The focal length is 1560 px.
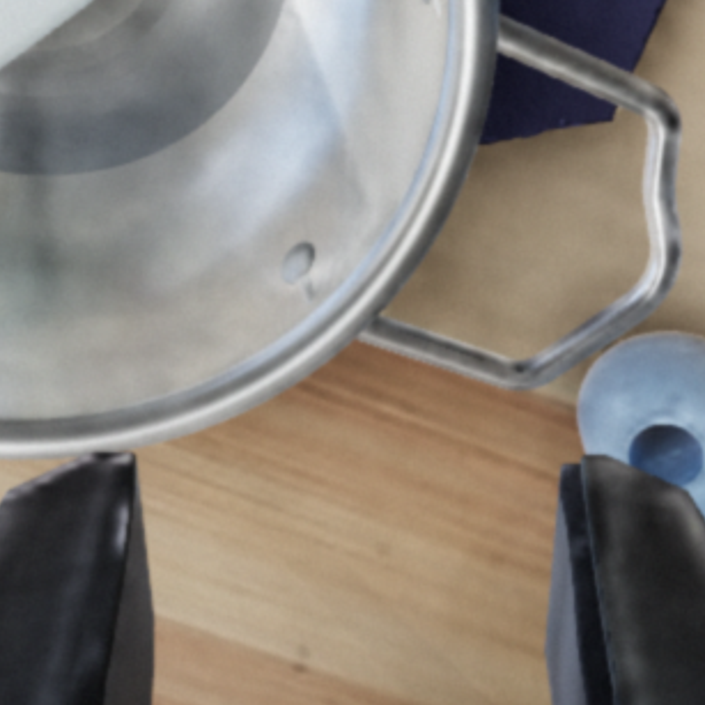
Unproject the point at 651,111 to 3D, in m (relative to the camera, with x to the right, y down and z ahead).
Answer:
(0.028, -0.022, 0.143)

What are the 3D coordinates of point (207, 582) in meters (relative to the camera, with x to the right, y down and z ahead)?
(-0.021, 0.034, 0.232)

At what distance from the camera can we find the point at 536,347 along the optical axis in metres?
0.208

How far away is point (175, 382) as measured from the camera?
16.3 cm

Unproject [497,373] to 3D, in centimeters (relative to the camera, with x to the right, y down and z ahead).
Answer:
(1.5, 0.2, 15.9)

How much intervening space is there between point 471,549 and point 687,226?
0.197 feet

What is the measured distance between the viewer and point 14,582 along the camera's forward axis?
128mm

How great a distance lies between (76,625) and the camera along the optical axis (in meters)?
0.124

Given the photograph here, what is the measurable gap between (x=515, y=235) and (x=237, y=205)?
43 millimetres

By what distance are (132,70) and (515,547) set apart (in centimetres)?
9.4

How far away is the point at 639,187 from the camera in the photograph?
0.635 feet

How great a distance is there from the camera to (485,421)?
215 mm

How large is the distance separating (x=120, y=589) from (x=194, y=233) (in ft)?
0.185

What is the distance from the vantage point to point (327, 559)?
229 millimetres

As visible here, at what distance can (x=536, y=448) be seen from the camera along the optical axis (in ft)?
0.712

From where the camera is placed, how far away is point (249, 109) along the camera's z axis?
17.0 cm
